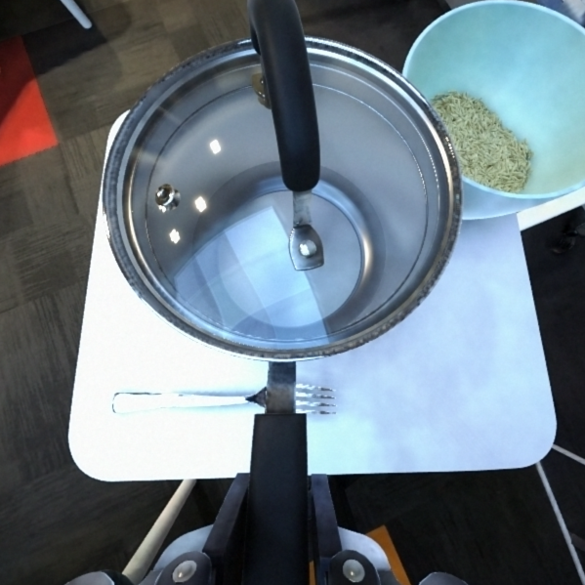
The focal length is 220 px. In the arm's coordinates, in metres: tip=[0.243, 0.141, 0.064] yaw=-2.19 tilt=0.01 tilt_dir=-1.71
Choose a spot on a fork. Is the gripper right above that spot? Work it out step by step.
Fork: at (157, 400)
Spot straight below the gripper: (289, 419)
Error right in the image ~ -0.113 m
Error up in the image ~ 0.015 m
Image right, in the arm's axes = (cos(yaw), sin(yaw)) = (cos(-2.19), sin(-2.19)) = (-0.580, -0.814)
Image up, in the arm's axes = (-sin(yaw), cos(yaw)) = (0.814, -0.580)
Move = error right * image right + error up * image up = -0.113 * (-0.580, -0.814) + 0.015 * (0.814, -0.580) = (0.078, 0.083) m
New position = tip + move = (0.243, 0.141) + (0.078, 0.083) = (0.321, 0.224) m
Distance to move = sqrt(0.078**2 + 0.083**2) = 0.114 m
Lined up (within 0.02 m)? 0.114 >= 0.02, so no
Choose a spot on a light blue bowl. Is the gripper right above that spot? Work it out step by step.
Light blue bowl: at (536, 79)
Spot straight below the gripper: (289, 419)
Error right in the image ~ 0.197 m
Error up in the image ~ 0.275 m
Image right, in the arm's axes = (cos(yaw), sin(yaw)) = (cos(-2.19), sin(-2.19)) = (-0.580, -0.814)
Image up, in the arm's axes = (-sin(yaw), cos(yaw)) = (0.814, -0.580)
Move = error right * image right + error up * image up = 0.197 * (-0.580, -0.814) + 0.275 * (0.814, -0.580) = (0.110, -0.320) m
New position = tip + move = (0.243, 0.141) + (0.110, -0.320) = (0.353, -0.179) m
Distance to move = sqrt(0.110**2 + (-0.320)**2) = 0.338 m
Lined up (within 0.02 m)? 0.338 >= 0.02, so no
